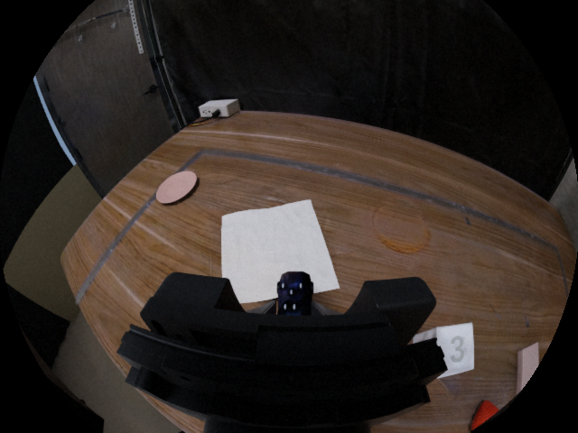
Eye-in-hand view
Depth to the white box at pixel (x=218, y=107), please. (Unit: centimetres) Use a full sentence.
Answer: The depth of the white box at pixel (x=218, y=107) is 57.5 centimetres.
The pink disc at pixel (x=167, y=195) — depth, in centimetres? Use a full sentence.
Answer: Along the camera's viewing axis, the pink disc at pixel (x=167, y=195) is 35.8 centimetres out.
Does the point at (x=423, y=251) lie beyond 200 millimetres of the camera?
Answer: Yes
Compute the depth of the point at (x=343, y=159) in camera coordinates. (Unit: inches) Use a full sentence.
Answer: Along the camera's viewing axis, the point at (x=343, y=159) is 15.5 inches out.
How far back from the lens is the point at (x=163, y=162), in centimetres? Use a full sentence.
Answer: The point at (x=163, y=162) is at a depth of 45.2 centimetres.
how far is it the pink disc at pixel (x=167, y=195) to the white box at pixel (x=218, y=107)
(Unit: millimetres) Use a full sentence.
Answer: The direct distance between the pink disc at pixel (x=167, y=195) and the white box at pixel (x=218, y=107) works out to 388 millimetres.
